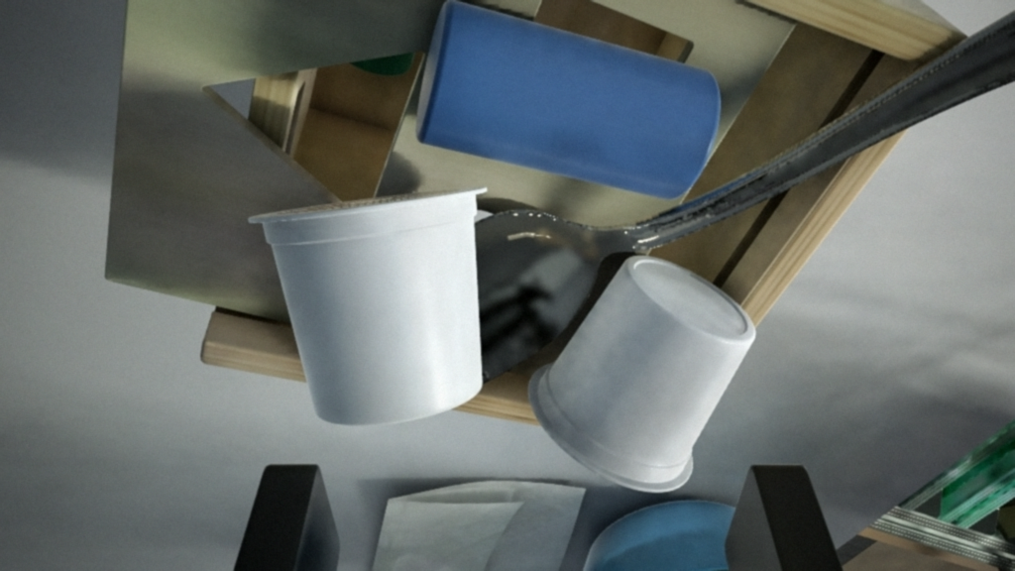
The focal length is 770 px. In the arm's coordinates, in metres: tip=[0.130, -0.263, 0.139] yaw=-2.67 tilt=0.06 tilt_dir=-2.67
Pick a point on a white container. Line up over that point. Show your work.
White container: pixel (626, 356)
Where the gripper would land: (500, 151)
Gap right in the picture ≈ 0.029 m
Gap up in the picture ≈ -0.038 m
Picture right, in the arm's axes = (cos(yaw), sin(yaw)) = (cos(-2.67), sin(-2.67)) = (-0.891, -0.454)
Picture up, in the arm's axes = (-sin(yaw), cos(yaw)) = (0.454, -0.891)
Move = gap right × picture right + gap up × picture up = 0.029 × (-0.891, -0.454) + (-0.038) × (0.454, -0.891) = (-0.043, 0.021) m
Target = tip + move = (0.130, -0.263) + (-0.043, 0.021) = (0.087, -0.242) m
Distance to move = √((-0.043)² + 0.021²) = 0.048 m
Lined up to begin with (within 0.02 m)? 0.048 ≥ 0.02, so no
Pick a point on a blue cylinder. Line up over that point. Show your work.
Blue cylinder: pixel (483, 61)
Where the gripper would land: (500, 151)
Gap right in the picture ≈ -0.004 m
Gap up in the picture ≈ 0.034 m
Picture right, in the arm's axes = (cos(yaw), sin(yaw)) = (cos(-2.67), sin(-2.67)) = (-0.891, -0.454)
Picture up, in the arm's axes = (-sin(yaw), cos(yaw)) = (0.454, -0.891)
Move = gap right × picture right + gap up × picture up = -0.004 × (-0.891, -0.454) + 0.034 × (0.454, -0.891) = (0.019, -0.028) m
Target = tip + move = (0.130, -0.263) + (0.019, -0.028) = (0.149, -0.291) m
Distance to move = √(0.019² + (-0.028)²) = 0.034 m
Lined up to begin with (within 0.02 m)? 0.034 ≥ 0.02, so no
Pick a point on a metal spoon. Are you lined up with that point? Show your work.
Metal spoon: pixel (523, 294)
Where the gripper would land: (500, 151)
Gap right in the picture ≈ 0.006 m
Gap up in the picture ≈ -0.045 m
Picture right, in the arm's axes = (cos(yaw), sin(yaw)) = (cos(-2.67), sin(-2.67)) = (-0.891, -0.454)
Picture up, in the arm's axes = (-sin(yaw), cos(yaw)) = (0.454, -0.891)
Move = gap right × picture right + gap up × picture up = 0.006 × (-0.891, -0.454) + (-0.045) × (0.454, -0.891) = (-0.026, 0.037) m
Target = tip + move = (0.130, -0.263) + (-0.026, 0.037) = (0.104, -0.226) m
Distance to move = √((-0.026)² + 0.037²) = 0.045 m
Lined up (within 0.02 m)? 0.045 ≥ 0.02, so no
